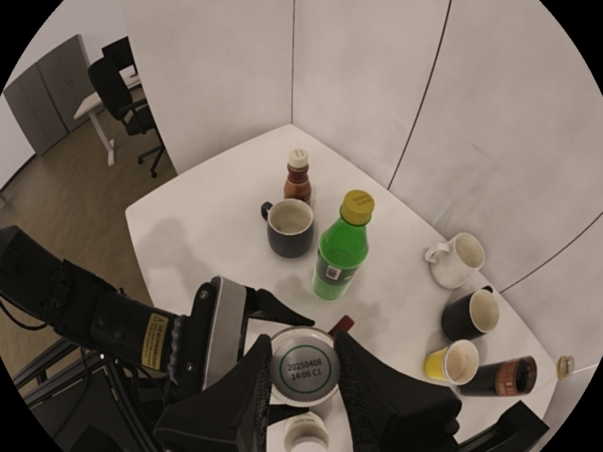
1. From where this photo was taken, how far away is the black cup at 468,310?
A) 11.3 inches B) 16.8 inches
A
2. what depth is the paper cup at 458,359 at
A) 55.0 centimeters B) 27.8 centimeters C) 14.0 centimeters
B
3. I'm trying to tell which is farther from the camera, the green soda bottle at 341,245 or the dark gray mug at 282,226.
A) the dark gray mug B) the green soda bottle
A
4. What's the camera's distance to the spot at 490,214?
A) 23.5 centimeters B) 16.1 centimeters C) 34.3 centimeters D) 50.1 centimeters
C
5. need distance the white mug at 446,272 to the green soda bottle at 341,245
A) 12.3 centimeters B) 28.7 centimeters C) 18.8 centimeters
B
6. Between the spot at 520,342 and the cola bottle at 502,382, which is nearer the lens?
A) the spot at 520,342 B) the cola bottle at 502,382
B
